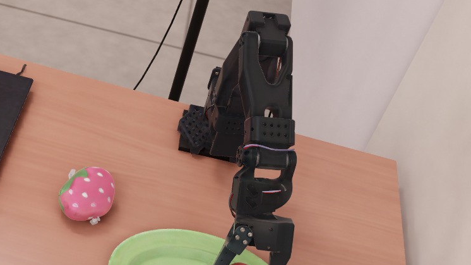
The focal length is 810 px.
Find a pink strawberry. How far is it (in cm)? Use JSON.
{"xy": [92, 194], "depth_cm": 97.4}
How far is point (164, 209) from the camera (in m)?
1.03
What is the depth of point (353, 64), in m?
1.71
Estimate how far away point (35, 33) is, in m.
2.43
